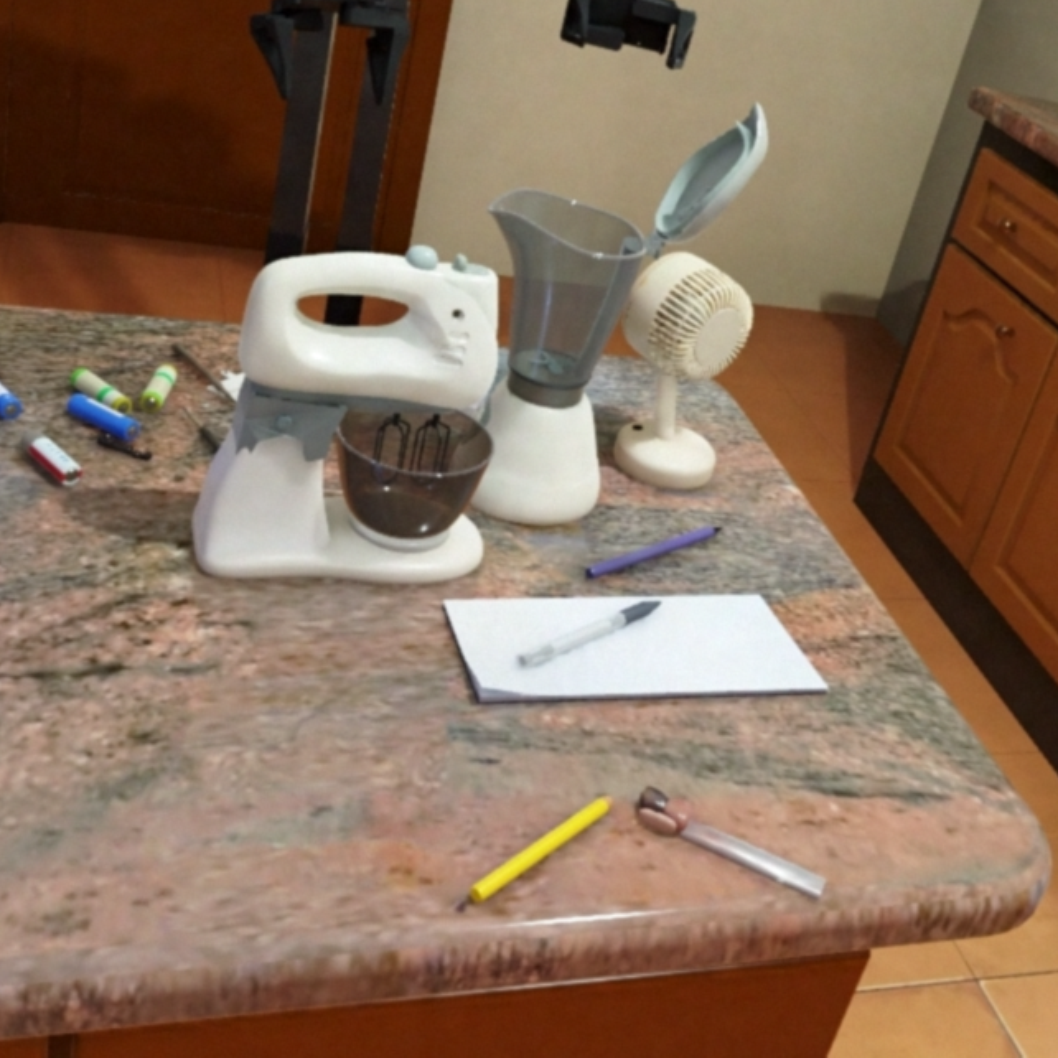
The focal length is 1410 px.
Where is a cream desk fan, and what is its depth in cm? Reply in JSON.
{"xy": [658, 312], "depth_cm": 104.8}
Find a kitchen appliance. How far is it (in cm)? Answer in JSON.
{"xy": [529, 485], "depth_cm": 95.5}
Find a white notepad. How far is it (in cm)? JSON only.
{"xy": [691, 660], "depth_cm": 86.6}
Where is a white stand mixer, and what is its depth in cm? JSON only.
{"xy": [454, 304], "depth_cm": 81.7}
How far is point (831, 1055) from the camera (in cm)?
173.6
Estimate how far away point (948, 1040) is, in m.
1.80
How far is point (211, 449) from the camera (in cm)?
94.9
